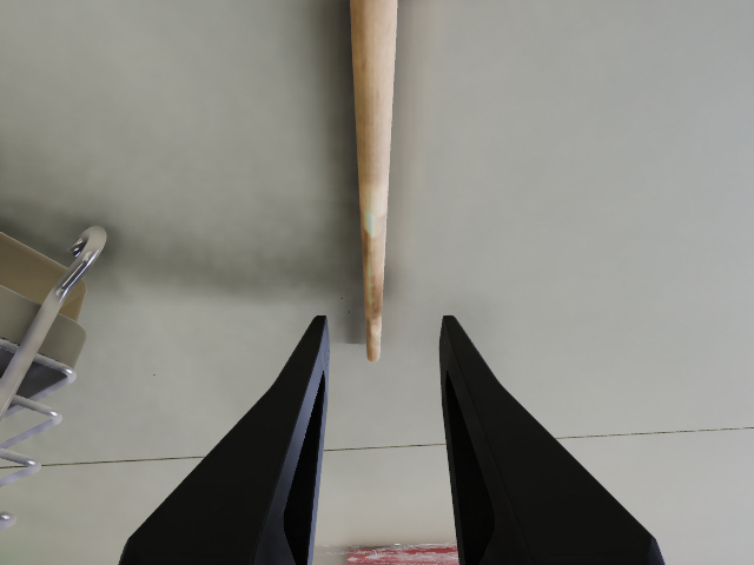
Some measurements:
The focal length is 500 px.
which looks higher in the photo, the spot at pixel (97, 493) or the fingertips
the fingertips

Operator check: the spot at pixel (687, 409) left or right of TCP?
right

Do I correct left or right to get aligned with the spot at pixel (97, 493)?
left

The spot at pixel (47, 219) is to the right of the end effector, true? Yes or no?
no

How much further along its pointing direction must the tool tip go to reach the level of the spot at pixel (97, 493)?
about 30 mm

